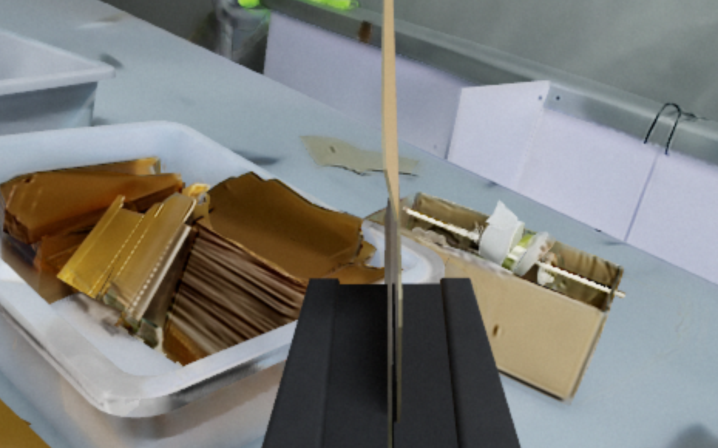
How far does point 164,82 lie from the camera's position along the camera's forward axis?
105.9 cm

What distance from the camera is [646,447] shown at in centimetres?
44.2

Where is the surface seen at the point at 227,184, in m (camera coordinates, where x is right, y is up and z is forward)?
(-0.101, 0.030, 0.505)

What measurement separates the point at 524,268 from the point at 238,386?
0.269 m

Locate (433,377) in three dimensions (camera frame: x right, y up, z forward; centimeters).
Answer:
(1.0, -2.0, 8.5)

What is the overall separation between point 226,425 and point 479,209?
20.58 inches

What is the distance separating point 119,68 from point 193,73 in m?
0.125

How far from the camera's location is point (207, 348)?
1.386ft

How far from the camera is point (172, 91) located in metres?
1.019

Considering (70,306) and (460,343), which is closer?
(460,343)

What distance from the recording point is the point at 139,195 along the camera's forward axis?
1.630 feet

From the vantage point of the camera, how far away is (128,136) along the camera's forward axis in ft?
1.839

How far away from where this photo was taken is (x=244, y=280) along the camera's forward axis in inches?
16.39

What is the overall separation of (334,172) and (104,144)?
1.096 feet

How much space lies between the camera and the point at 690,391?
0.516 meters

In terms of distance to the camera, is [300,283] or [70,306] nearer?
[300,283]

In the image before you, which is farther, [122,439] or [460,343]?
[122,439]

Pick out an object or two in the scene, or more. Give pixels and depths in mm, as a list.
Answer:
- folded cardboard blanks [59, 196]: 468 mm
